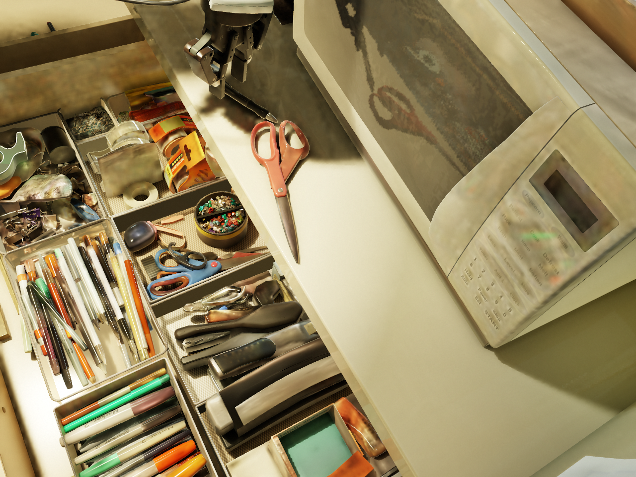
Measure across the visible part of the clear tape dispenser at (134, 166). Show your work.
Actual size ≈ 9.1 cm
Edge pixels: (101, 178), (159, 158)
Size in pixels = √((159 − 101)² + (178 − 158)²) = 61 px
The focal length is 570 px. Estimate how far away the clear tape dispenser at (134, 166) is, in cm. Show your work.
Depth = focal length × actual size ÷ size in pixels = 570 × 9.1 ÷ 61 = 85.0 cm
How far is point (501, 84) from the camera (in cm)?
48.8
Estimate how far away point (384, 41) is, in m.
0.610
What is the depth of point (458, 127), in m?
0.550
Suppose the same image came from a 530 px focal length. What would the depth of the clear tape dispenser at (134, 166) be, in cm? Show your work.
Depth = focal length × actual size ÷ size in pixels = 530 × 9.1 ÷ 61 = 79.1 cm
